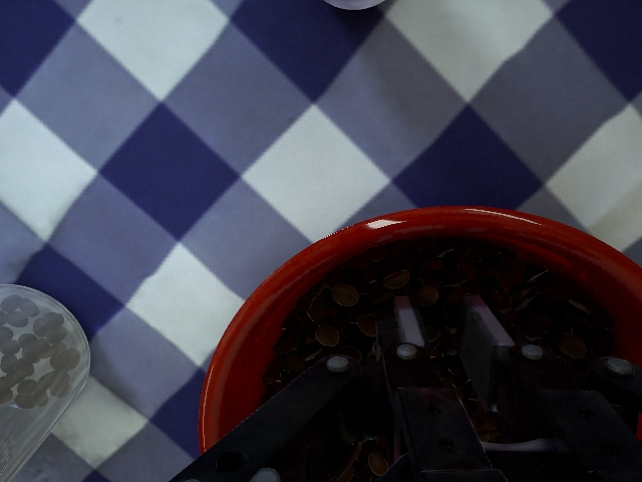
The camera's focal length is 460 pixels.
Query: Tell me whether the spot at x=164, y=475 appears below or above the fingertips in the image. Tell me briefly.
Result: In the image, the spot at x=164, y=475 is below the fingertips.
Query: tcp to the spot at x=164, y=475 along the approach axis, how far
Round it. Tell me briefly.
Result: Roughly 3 cm ahead of the tips.
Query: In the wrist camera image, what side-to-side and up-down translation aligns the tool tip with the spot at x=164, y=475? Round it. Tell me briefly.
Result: Slide 12 cm left and 10 cm down.
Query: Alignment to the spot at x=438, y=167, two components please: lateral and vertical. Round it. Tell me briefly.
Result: Go 0 cm right and 5 cm up.
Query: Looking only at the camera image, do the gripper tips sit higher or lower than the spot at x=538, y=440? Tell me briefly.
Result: In the camera image, the gripper tips appear higher than the spot at x=538, y=440.
